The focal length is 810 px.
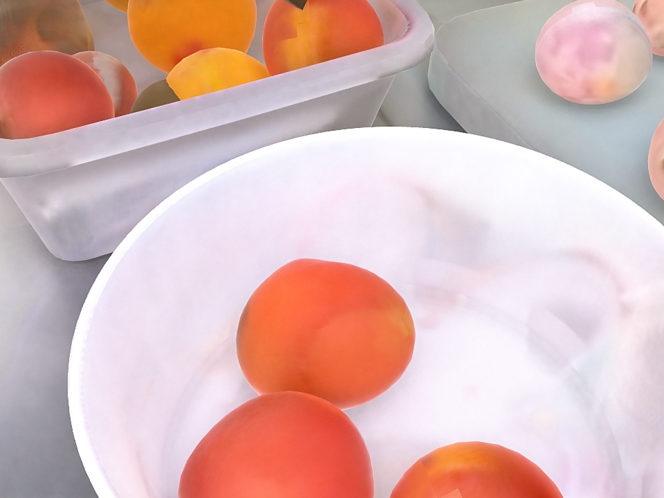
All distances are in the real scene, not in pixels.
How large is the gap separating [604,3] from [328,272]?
0.200 meters

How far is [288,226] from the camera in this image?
1.012ft

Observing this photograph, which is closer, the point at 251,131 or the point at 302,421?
the point at 302,421

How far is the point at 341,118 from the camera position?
0.348 meters

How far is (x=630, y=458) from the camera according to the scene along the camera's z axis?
10.69 inches

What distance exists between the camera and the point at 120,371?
248 mm

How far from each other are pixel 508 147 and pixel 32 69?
0.171 m

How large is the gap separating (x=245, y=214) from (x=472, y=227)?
0.286 ft

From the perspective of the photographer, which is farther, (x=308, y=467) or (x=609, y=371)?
(x=609, y=371)

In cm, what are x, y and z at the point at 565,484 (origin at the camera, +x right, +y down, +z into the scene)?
(8.0, 8.1, 27.7)

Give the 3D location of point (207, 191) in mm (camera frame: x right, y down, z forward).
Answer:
(-42, -20, 278)

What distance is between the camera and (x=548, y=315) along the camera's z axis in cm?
31.0

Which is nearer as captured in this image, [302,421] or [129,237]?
[302,421]

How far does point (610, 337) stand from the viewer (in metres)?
0.285

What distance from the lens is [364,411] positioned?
296 millimetres

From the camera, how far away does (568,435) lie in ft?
0.953

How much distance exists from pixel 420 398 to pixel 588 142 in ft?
0.500

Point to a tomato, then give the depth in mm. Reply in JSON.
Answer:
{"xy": [292, 324], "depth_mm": 261}
